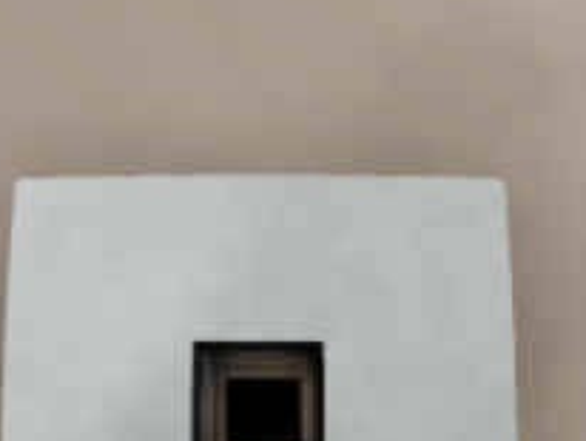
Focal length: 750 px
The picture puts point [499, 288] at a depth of 10 cm.
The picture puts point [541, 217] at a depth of 15 cm.
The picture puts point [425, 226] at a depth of 10 cm.
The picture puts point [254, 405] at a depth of 13 cm.
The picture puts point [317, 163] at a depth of 15 cm.
